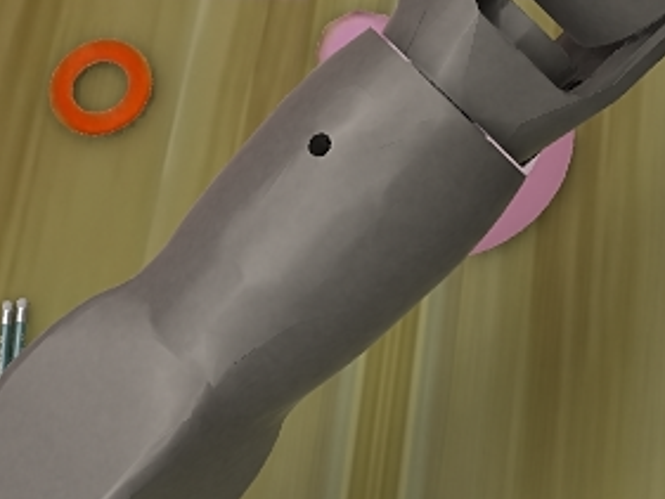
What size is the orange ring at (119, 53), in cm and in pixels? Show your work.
Real size ≈ 7.5 cm
Edge pixels: (50, 87), (150, 87)
Size in the image = 150 - 50 = 100 px
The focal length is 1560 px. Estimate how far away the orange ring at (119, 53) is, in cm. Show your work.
Distance = focal length * real size / size in the image = 1560 * 7.5 / 100 = 117.0 cm
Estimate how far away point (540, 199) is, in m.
1.026
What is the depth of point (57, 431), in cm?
66.7
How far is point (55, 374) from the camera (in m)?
0.676
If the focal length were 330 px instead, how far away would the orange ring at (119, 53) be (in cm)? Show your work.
Distance = focal length * real size / size in the image = 330 * 7.5 / 100 = 24.8 cm
